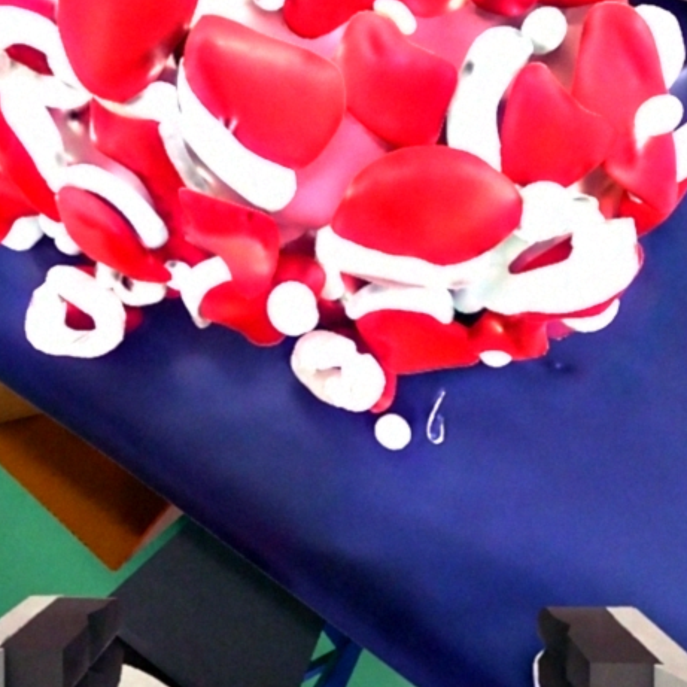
how far should the hand go to the side and up or down to be in front of the little hat near (97, 2)
Answer in a sentence.
The offset is 0.083 m left and 0.172 m up.

What's the along-axis gap between the gripper tips and the little hat near (97, 2)? Tell me briefly.
0.079 m from the fingertips.

